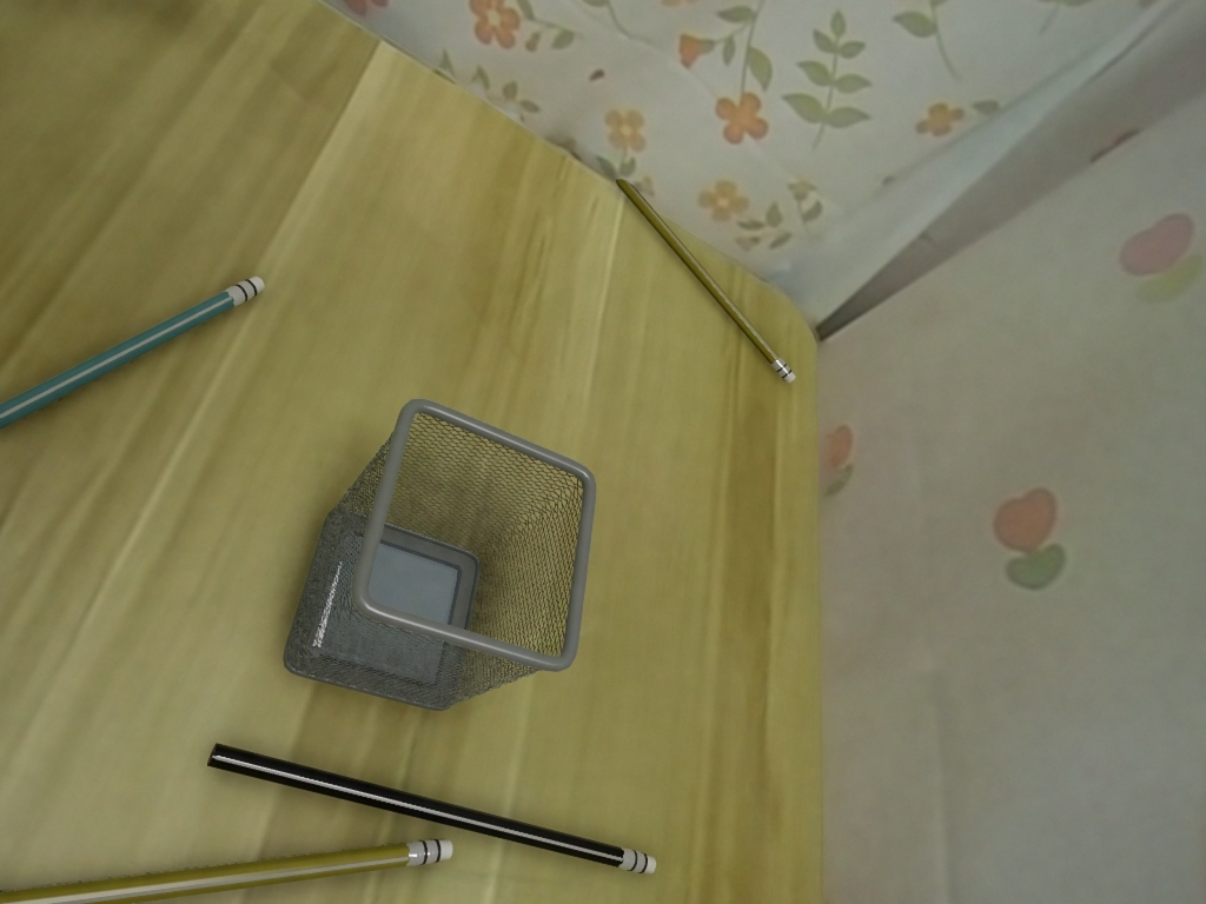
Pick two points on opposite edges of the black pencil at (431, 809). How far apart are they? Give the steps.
Physical size ≈ 18.1 cm
Edge pixels: (211, 754), (655, 865)
Size in pixels = √((655 − 211)² + (865 − 754)²) = 458 px
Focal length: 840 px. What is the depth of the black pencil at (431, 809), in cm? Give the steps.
Depth = focal length × physical size / size in pixels = 840 × 18.1 / 458 = 33.2 cm
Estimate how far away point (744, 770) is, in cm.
40.7
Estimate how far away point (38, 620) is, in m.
0.28
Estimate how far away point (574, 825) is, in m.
0.35
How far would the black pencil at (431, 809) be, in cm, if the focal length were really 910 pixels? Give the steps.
Depth = focal length × physical size / size in pixels = 910 × 18.1 / 458 = 36.0 cm
